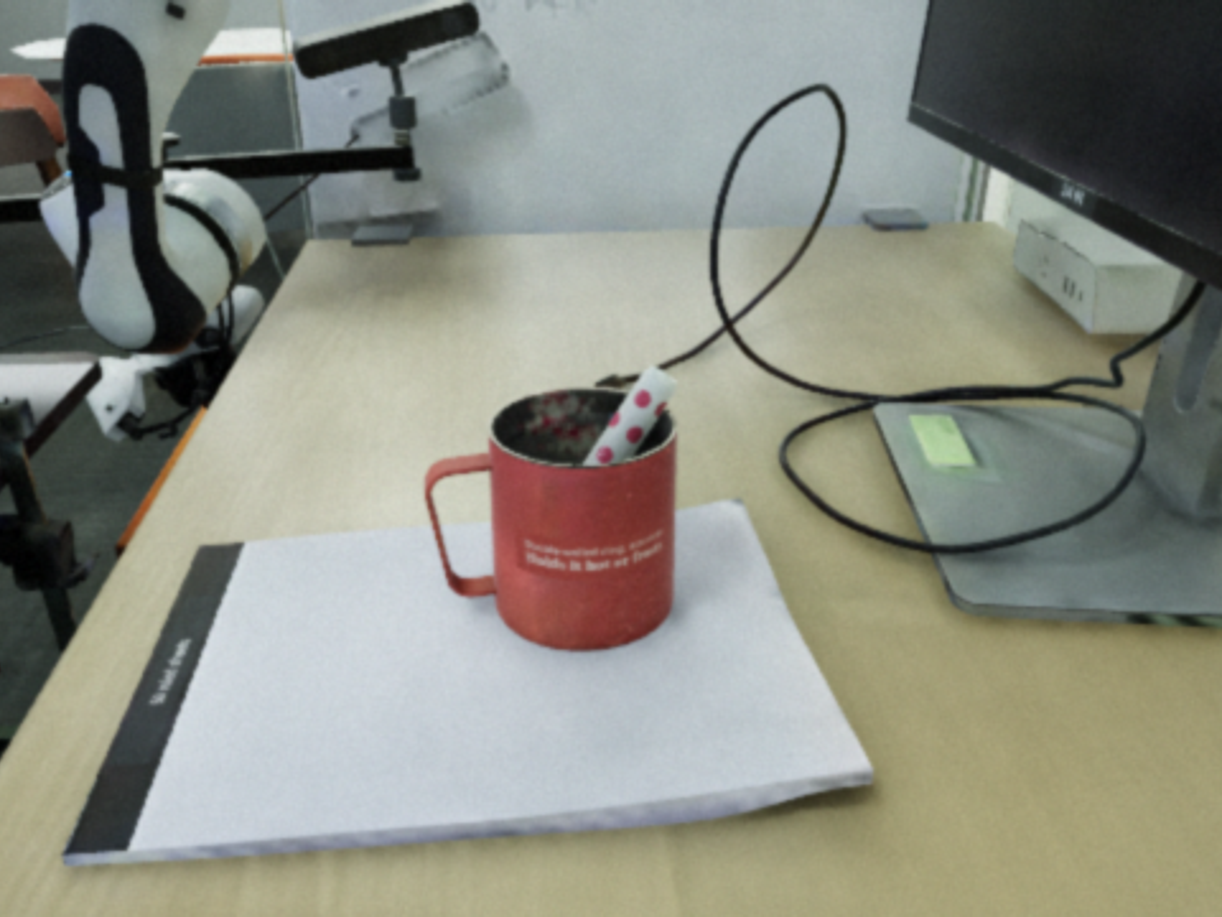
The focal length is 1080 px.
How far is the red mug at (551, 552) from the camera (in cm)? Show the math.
Actual size ~ 12.1 cm
Endpoints: (551, 390), (551, 649)
Size in pixels = 649 - 390 = 259 px
Distance from the camera = focal length * actual size / size in pixels = 1080 * 12.1 / 259 = 50.5 cm
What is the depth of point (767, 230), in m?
1.152
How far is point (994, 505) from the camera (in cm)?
59.6
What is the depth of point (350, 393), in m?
0.771
